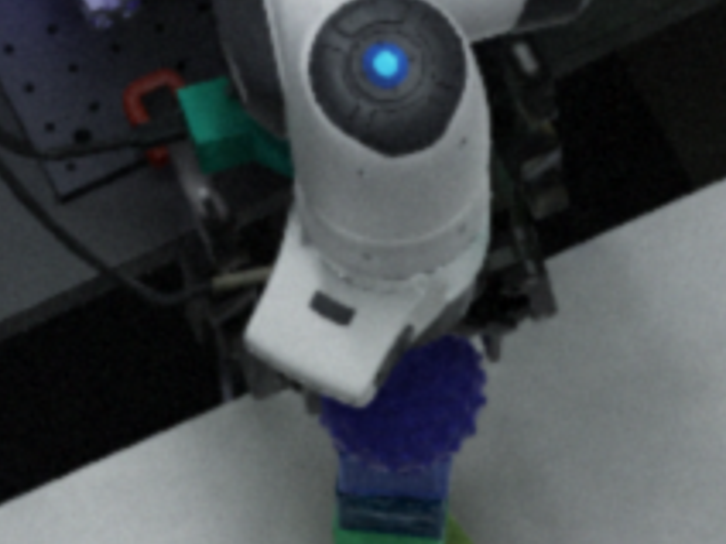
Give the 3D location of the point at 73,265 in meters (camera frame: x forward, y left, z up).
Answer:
(2.837, 0.151, 0.004)

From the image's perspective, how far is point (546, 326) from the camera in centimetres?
293.7

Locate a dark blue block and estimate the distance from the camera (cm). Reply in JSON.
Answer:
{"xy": [354, 511], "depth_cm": 275.6}

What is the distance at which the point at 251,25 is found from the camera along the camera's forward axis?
7.788 ft

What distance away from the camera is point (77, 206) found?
9.349 feet

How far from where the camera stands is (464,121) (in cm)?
232.3

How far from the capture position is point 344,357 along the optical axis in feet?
7.958

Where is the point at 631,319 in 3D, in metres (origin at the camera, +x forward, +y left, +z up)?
(2.937, -0.145, -0.026)

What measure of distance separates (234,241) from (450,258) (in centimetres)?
40.9

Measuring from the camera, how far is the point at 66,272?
283.5 cm

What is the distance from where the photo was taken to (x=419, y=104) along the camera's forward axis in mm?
2312

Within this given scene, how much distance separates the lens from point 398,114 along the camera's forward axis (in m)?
2.311
